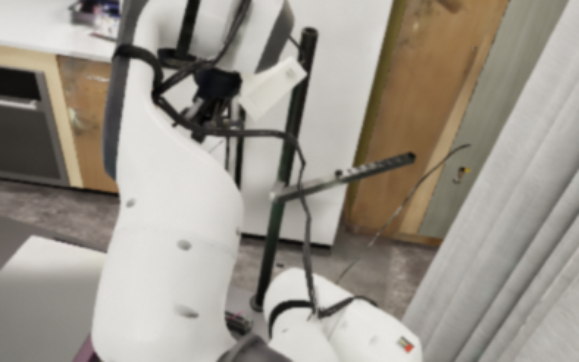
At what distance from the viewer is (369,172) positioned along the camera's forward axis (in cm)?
104.2

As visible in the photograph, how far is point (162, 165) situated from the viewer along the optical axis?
0.42 metres

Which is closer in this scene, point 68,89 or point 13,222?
point 13,222

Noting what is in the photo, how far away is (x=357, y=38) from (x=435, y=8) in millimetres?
328

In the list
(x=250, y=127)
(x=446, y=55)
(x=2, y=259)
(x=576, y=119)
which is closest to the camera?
(x=576, y=119)

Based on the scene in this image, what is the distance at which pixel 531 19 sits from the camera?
176.0 centimetres

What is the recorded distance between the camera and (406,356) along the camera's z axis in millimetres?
669

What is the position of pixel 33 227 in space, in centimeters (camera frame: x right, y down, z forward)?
(-67.4, 12.1, 131.9)

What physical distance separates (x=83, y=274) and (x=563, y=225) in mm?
1006

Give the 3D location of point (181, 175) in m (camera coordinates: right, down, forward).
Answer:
(-0.092, -0.005, 0.420)

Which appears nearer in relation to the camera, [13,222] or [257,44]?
[257,44]

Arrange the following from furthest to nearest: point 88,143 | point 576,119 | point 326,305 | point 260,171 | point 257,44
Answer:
point 88,143 > point 260,171 > point 576,119 > point 326,305 > point 257,44

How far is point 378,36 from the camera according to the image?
1723 millimetres

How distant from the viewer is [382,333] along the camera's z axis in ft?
2.24

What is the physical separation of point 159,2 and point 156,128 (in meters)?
0.14

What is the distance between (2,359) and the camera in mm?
898

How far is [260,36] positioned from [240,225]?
0.678ft

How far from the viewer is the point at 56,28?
2.18 m

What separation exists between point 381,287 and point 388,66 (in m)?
1.07

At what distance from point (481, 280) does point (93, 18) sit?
6.719 feet

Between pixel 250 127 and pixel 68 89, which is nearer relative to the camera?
pixel 250 127

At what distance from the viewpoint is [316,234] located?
2.40 metres

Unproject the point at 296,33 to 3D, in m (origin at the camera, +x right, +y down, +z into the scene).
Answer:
(0.025, -0.536, 1.751)
